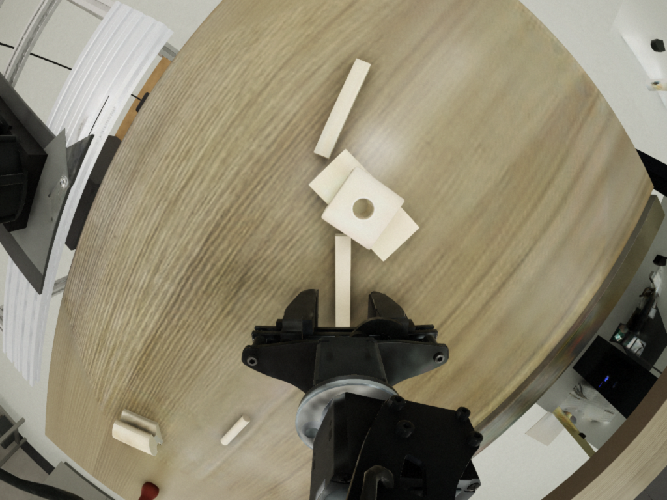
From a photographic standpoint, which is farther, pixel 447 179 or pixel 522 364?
pixel 522 364

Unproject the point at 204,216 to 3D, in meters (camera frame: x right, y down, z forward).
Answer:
(-0.091, -0.024, 0.206)

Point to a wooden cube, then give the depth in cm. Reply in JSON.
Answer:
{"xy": [381, 210], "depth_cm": 14.4}

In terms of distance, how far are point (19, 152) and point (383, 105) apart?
12.65 inches

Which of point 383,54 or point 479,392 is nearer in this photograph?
point 383,54

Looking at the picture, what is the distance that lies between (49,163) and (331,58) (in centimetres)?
27.0

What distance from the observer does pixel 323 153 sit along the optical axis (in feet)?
0.611

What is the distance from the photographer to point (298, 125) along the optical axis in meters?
0.192

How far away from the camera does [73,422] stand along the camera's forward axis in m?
0.266

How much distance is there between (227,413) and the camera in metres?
0.245

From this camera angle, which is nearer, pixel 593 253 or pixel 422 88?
pixel 422 88

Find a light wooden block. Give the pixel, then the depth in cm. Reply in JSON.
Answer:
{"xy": [145, 436], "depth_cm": 22.9}

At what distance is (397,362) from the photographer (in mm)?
141

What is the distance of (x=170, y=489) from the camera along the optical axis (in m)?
0.283

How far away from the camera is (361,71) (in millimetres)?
174

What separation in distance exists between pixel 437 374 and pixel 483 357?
0.139 ft

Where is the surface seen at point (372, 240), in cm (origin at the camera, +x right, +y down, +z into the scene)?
(1.9, -0.4, 14.7)

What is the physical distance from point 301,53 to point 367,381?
0.653ft

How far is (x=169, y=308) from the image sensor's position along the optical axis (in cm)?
22.2
